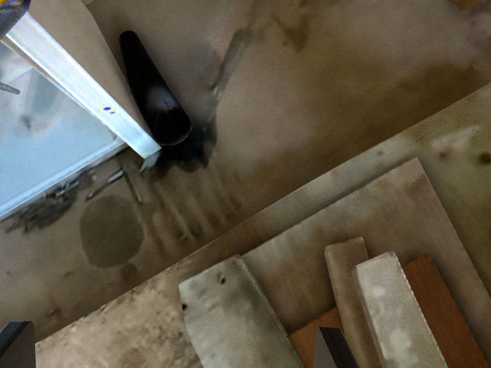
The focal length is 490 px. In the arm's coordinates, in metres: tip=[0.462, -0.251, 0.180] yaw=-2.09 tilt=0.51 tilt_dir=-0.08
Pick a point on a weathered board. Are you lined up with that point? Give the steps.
Weathered board: at (223, 320)
Going straight down, the gripper lands at: (243, 329)
Offset right in the image ≈ -0.012 m
Offset up in the image ≈ 0.005 m
Image right, in the arm's axes = (cos(yaw), sin(yaw)) = (cos(-2.09), sin(-2.09)) = (-0.496, -0.868)
Image up, in the arm's axes = (-sin(yaw), cos(yaw)) = (0.868, -0.496)
Move = offset right × image right + offset up × image up = -0.012 × (-0.496, -0.868) + 0.005 × (0.868, -0.496) = (0.010, 0.008) m
New position = tip + move = (0.462, -0.251) + (0.010, 0.008) = (0.472, -0.243) m
Distance to move = √(0.010² + 0.008²) = 0.013 m
Lined up (within 0.02 m)? 0.013 < 0.02, so yes
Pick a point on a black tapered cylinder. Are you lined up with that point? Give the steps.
Black tapered cylinder: at (140, 79)
Going straight down, the gripper lands at: (243, 329)
Offset right in the image ≈ -0.092 m
Offset up in the image ≈ 0.191 m
Image right, in the arm's axes = (cos(yaw), sin(yaw)) = (cos(-2.09), sin(-2.09)) = (-0.496, -0.868)
Image up, in the arm's axes = (-sin(yaw), cos(yaw)) = (0.868, -0.496)
Move = offset right × image right + offset up × image up = -0.092 × (-0.496, -0.868) + 0.191 × (0.868, -0.496) = (0.211, -0.015) m
New position = tip + move = (0.462, -0.251) + (0.211, -0.015) = (0.673, -0.266) m
Distance to move = √(0.211² + (-0.015)²) = 0.212 m
Lined up (within 0.02 m)? 0.212 ≥ 0.02, so no
